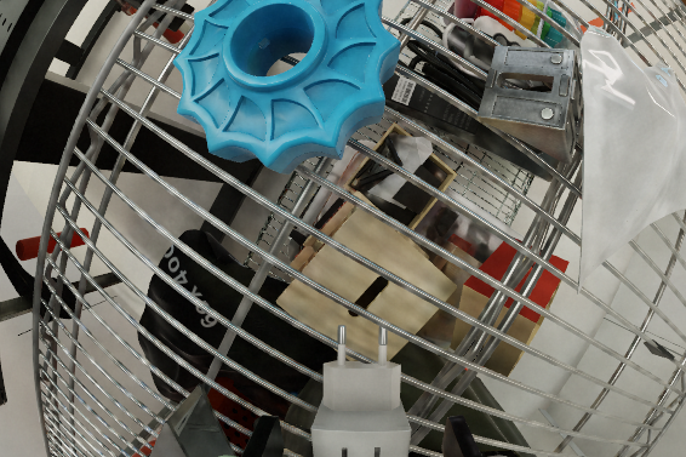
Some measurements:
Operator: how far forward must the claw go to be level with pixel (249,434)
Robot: ~1.5 cm
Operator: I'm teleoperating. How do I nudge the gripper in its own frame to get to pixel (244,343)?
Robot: left 19.6 cm, then down 14.2 cm, then forward 32.4 cm
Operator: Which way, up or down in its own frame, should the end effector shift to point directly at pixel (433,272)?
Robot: up
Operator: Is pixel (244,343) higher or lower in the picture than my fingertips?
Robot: higher
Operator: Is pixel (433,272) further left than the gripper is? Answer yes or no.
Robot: no
